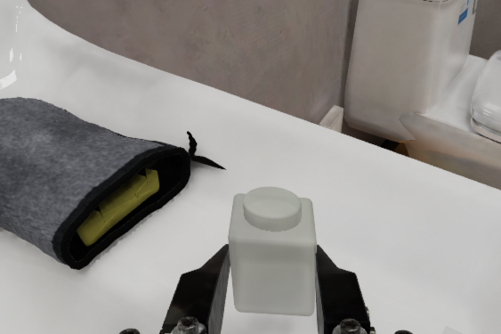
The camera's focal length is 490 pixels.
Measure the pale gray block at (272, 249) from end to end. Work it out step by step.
Physical size ≈ 5.0 cm
Edges: (272, 187), (272, 314)
Size in pixels = 314 − 187 = 127 px
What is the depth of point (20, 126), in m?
0.303
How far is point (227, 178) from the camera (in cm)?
30.0
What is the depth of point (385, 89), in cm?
101.8
